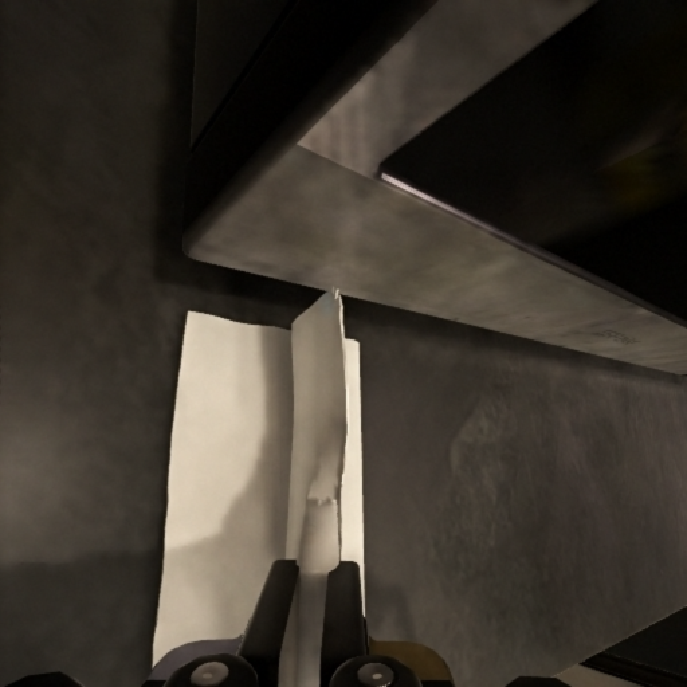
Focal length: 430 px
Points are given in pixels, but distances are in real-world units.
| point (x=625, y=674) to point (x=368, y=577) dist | 56.4cm |
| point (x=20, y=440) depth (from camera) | 10.4cm |
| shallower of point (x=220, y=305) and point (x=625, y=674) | Point (x=220, y=305) |
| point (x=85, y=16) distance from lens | 13.5cm |
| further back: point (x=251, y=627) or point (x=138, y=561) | Point (x=138, y=561) |
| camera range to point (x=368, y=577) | 16.0cm |
